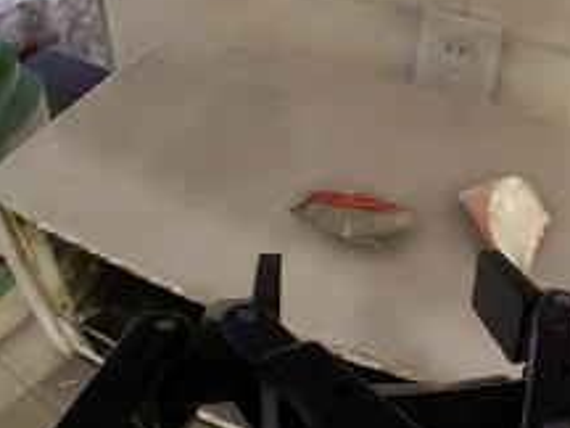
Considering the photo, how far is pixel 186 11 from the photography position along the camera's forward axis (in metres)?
0.522

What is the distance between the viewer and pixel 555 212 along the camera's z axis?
0.845 ft

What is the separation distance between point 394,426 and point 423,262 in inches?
6.71

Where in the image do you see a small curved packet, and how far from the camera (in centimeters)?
(502, 202), 23.7 centimeters

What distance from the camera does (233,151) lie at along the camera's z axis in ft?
0.976

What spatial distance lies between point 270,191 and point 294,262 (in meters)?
0.050

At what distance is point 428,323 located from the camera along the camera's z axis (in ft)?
0.702

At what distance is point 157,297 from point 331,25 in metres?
0.283

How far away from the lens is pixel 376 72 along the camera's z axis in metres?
0.452

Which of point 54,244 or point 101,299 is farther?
point 101,299

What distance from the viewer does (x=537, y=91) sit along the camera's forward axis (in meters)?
0.381

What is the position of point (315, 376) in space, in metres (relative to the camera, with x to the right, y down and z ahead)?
(0.005, 0.029, 0.088)

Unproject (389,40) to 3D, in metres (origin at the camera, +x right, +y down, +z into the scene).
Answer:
(0.091, -0.149, 0.424)

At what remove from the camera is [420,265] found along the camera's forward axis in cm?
23.7

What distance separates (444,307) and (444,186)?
81 millimetres

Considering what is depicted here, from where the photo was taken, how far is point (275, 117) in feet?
1.057
